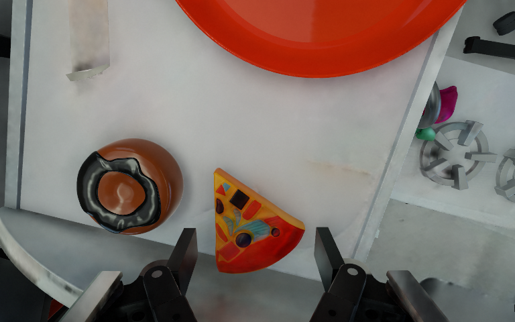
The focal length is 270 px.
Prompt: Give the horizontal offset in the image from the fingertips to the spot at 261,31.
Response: 3 millimetres to the right.

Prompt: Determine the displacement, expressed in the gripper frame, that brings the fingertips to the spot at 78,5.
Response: 105 millimetres to the left, then 137 millimetres up, then 30 millimetres forward.

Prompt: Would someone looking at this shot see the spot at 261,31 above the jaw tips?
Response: Yes.

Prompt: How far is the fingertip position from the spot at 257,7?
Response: 137 millimetres.

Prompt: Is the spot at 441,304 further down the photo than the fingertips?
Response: Yes.

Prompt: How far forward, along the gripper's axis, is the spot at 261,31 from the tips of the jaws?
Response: 24 millimetres.

